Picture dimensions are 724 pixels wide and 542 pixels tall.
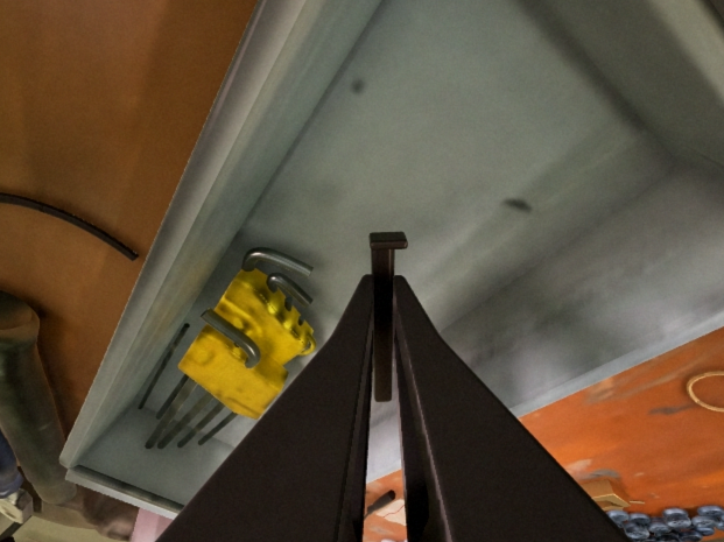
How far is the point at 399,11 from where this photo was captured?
82mm

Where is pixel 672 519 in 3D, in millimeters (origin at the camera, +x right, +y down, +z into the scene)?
(209, 165, 222)

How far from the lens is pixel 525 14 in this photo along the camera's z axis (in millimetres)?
78

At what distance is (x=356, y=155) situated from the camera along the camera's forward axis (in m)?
0.108

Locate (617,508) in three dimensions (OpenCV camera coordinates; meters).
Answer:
(0.169, 0.155, 0.219)

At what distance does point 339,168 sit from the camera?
112 millimetres

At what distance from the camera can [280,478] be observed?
0.136 ft

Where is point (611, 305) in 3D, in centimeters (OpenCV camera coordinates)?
(7.4, 1.0, 9.3)

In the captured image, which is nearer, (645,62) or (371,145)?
(645,62)

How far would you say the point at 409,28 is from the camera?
84 mm

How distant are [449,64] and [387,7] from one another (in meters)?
0.022

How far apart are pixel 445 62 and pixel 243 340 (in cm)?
12.7

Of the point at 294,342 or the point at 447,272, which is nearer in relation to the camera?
the point at 447,272

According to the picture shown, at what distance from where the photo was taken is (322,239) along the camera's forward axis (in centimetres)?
13.2

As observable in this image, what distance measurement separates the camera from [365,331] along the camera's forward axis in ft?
0.229

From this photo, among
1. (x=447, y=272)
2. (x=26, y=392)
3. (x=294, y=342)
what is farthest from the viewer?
(x=26, y=392)

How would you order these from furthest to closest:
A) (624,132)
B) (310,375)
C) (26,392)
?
(26,392), (624,132), (310,375)

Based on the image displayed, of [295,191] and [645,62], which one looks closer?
[645,62]

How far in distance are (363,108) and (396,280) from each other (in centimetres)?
5.5

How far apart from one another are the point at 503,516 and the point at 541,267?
0.102 m

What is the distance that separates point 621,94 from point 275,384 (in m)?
0.170

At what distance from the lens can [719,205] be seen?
0.080m

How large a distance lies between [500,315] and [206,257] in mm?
111
